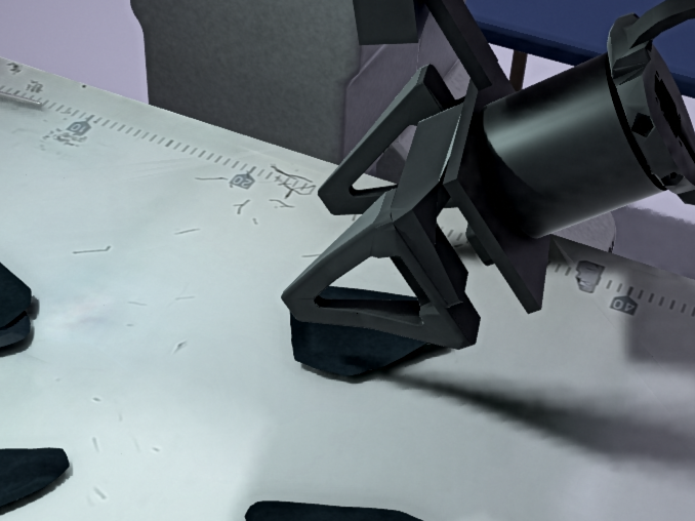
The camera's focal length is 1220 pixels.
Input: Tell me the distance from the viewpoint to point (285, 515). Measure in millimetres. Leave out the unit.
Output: 453
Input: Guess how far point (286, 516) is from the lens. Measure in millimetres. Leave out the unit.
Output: 452
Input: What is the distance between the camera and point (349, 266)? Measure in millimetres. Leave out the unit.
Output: 471
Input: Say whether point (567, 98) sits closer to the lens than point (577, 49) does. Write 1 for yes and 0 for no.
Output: 1
